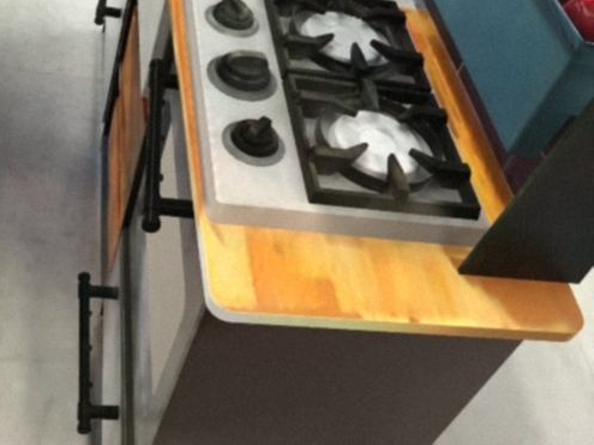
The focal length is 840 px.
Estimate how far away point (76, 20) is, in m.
1.686
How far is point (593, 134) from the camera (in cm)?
52.4
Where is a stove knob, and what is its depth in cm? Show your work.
Position in the image: (229, 68)
Edges: (217, 70), (269, 70)
Apparent size = 269 - 217 = 52 px
Physical size ≈ 4.5 cm
Depth = focal length × physical size / apparent size = 840 × 4.5 / 52 = 72.7 cm
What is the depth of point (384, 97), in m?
0.705
